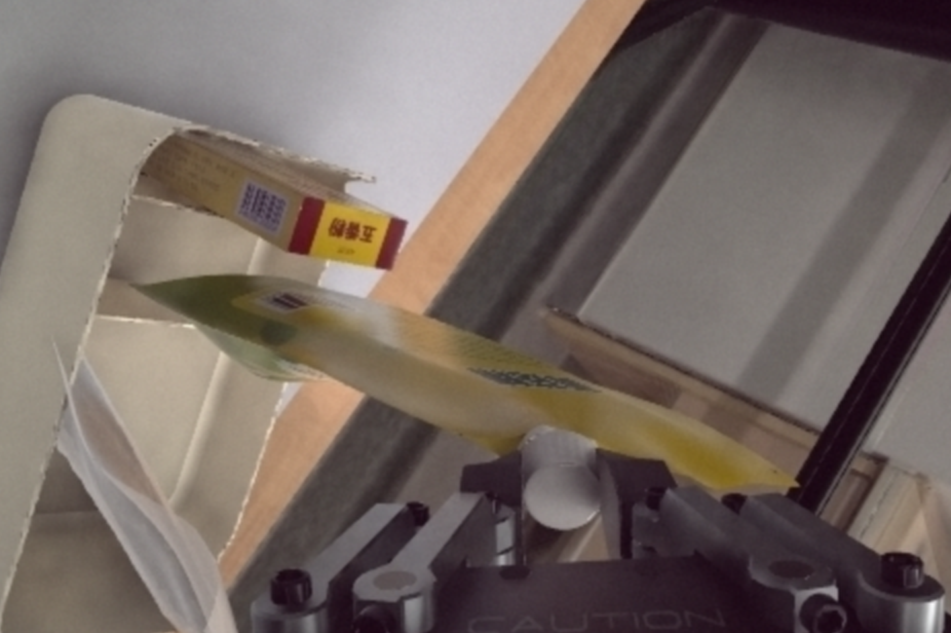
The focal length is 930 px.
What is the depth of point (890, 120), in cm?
162.7
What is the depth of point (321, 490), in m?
1.51
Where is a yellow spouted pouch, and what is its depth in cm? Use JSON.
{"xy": [502, 407], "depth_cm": 25.4}
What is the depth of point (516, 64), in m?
0.60
